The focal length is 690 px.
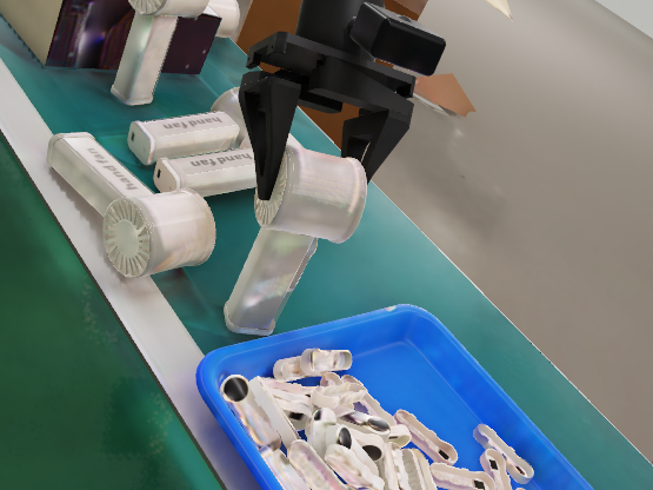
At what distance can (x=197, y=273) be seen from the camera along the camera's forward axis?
1.824 ft

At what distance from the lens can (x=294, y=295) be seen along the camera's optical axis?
0.587 meters

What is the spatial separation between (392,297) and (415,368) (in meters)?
0.090

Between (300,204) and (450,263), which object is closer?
(300,204)

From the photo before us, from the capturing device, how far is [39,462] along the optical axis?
38.3cm

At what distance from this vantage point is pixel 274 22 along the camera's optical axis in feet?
5.215

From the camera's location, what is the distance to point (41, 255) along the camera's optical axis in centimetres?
50.0

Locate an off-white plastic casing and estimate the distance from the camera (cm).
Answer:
[427,437], 51.0 cm

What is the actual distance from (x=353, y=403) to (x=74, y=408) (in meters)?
0.189

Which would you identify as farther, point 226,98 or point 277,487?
point 226,98

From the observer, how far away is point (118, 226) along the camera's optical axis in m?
0.498

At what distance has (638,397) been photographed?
212.2cm

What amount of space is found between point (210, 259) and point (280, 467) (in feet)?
0.697

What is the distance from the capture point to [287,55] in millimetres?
452

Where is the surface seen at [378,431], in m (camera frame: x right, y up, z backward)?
(0.034, -0.123, -0.456)

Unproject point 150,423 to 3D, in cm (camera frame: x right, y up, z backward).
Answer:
(-10.7, -10.8, -42.9)

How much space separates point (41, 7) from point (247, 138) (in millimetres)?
236

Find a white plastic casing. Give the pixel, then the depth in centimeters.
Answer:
[270,409], 43.2 centimeters

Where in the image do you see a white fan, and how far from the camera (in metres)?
(281, 240), 0.470 metres

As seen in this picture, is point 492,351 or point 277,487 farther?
point 492,351
